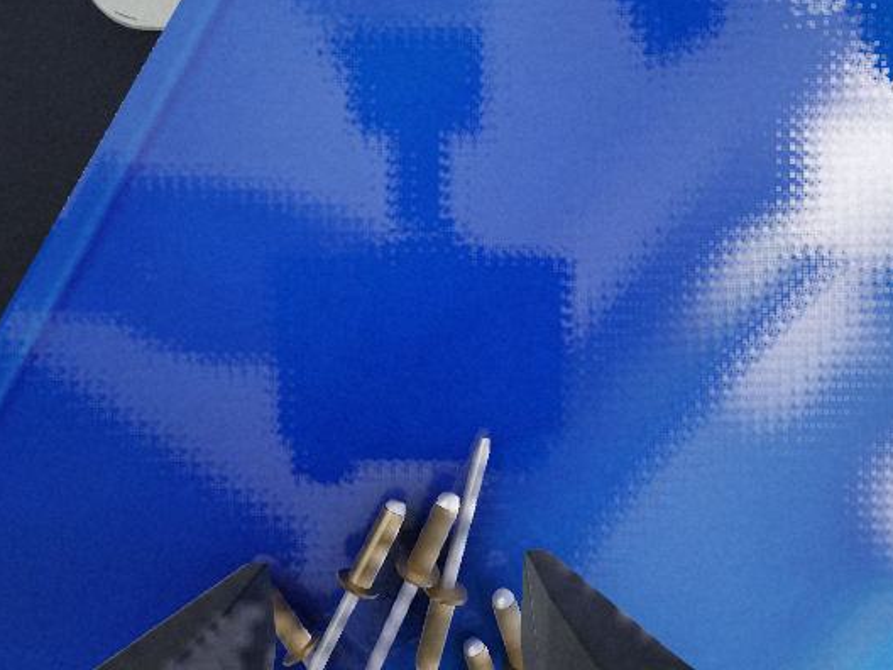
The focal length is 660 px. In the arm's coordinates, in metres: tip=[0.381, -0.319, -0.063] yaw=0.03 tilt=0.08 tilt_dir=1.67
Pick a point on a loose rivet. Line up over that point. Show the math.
Loose rivet: at (381, 533)
Where the gripper would land: (403, 516)
Gap right in the image ≈ -0.003 m
Gap up in the image ≈ -0.002 m
Image right, in the arm's axes = (cos(yaw), sin(yaw)) = (cos(0.03), sin(0.03)) = (1.000, 0.030)
Image up, in the arm's axes = (-sin(yaw), cos(yaw)) = (-0.030, 1.000)
Move = gap right × image right + gap up × image up = -0.003 × (1.000, 0.030) + (-0.002) × (-0.030, 1.000) = (-0.003, -0.002) m
New position = tip + move = (0.381, -0.319) + (-0.003, -0.002) = (0.378, -0.321) m
Length of the move = √((-0.003)² + (-0.002)²) = 0.004 m
Lined up before moving (within 0.02 m)? 0.004 < 0.02, so yes
